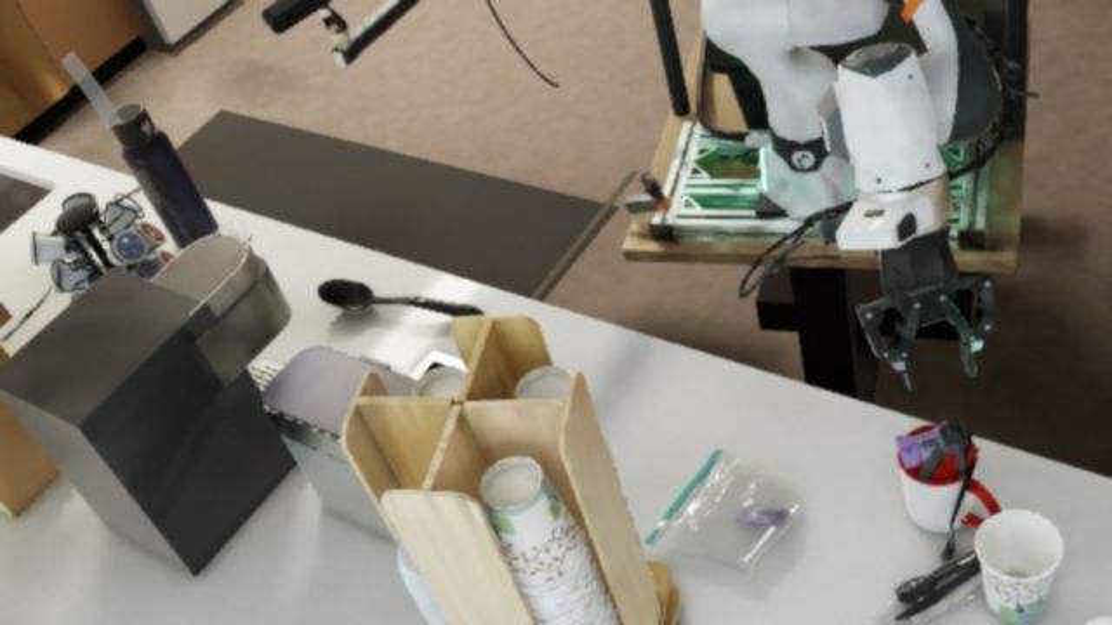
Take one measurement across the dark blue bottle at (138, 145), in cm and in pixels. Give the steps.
True size ~ 8.2 cm
Edge pixels: (121, 156), (163, 130)
Size in the image = sqrt((163 - 121)**2 + (156 - 130)**2) = 49 px
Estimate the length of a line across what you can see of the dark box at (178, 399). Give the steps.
True size ~ 38.2 cm
Edge pixels: (76, 489), (288, 304)
Size in the image = sqrt((288 - 76)**2 + (489 - 304)**2) = 281 px
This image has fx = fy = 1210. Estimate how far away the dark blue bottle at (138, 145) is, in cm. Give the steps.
Distance = focal length * true size / size in the image = 1210 * 8.2 / 49 = 202.5 cm
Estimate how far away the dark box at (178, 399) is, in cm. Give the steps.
Distance = focal length * true size / size in the image = 1210 * 38.2 / 281 = 164.5 cm
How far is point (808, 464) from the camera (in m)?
1.557
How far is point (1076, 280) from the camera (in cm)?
281.2
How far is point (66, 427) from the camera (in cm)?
147.8
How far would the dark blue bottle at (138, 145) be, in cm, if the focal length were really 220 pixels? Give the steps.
Distance = focal length * true size / size in the image = 220 * 8.2 / 49 = 36.8 cm
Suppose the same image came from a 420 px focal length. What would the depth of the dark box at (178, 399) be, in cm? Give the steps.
Distance = focal length * true size / size in the image = 420 * 38.2 / 281 = 57.1 cm
